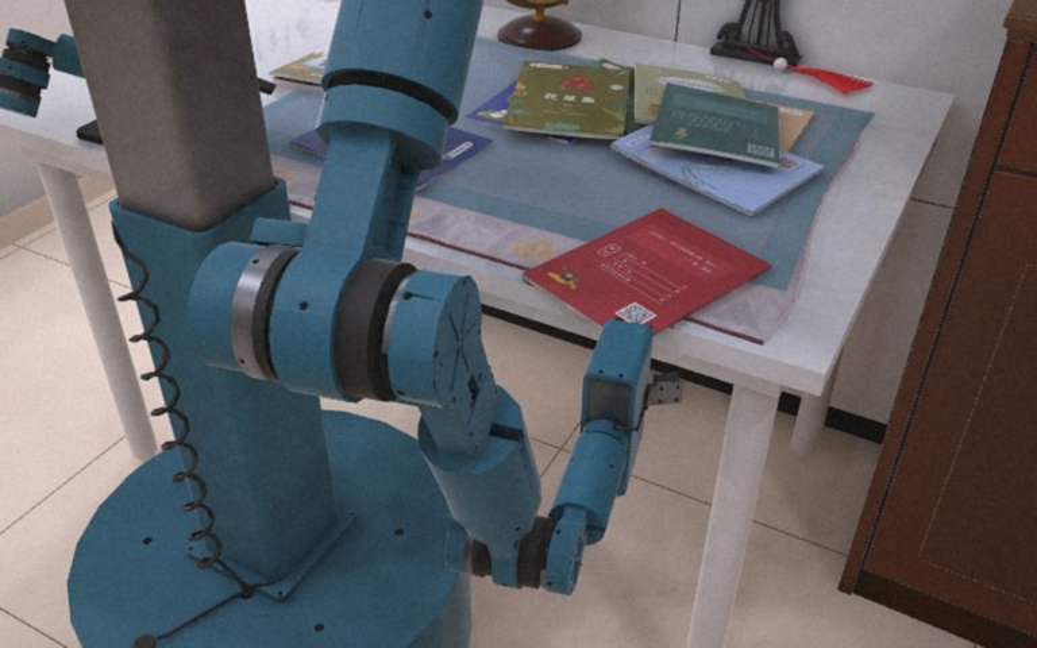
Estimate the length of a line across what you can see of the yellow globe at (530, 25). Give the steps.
Actual size ≈ 12.2 cm
Edges: (504, 25), (573, 25)
Apparent size = 573 − 504 = 69 px
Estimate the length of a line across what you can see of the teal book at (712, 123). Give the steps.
Actual size ≈ 16.9 cm
Edges: (657, 114), (778, 134)
Apparent size = √((778 − 657)² + (134 − 114)²) = 123 px
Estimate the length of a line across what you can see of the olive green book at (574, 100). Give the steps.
Actual size ≈ 16.9 cm
Edges: (511, 95), (626, 105)
Apparent size = √((626 − 511)² + (105 − 95)²) = 115 px
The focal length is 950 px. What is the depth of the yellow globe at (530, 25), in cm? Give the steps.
Depth = focal length × actual size ÷ apparent size = 950 × 12.2 ÷ 69 = 168.0 cm
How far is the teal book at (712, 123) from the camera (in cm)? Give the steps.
Depth = focal length × actual size ÷ apparent size = 950 × 16.9 ÷ 123 = 130.5 cm
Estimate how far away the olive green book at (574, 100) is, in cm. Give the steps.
Depth = focal length × actual size ÷ apparent size = 950 × 16.9 ÷ 115 = 139.6 cm
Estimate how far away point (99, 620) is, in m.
1.259
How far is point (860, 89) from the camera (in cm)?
151.5
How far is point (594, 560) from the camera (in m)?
1.698
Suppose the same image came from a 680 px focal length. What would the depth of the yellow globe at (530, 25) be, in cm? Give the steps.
Depth = focal length × actual size ÷ apparent size = 680 × 12.2 ÷ 69 = 120.2 cm
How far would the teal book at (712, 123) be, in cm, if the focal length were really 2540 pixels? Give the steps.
Depth = focal length × actual size ÷ apparent size = 2540 × 16.9 ÷ 123 = 349.0 cm
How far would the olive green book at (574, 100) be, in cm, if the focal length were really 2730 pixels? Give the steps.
Depth = focal length × actual size ÷ apparent size = 2730 × 16.9 ÷ 115 = 401.2 cm
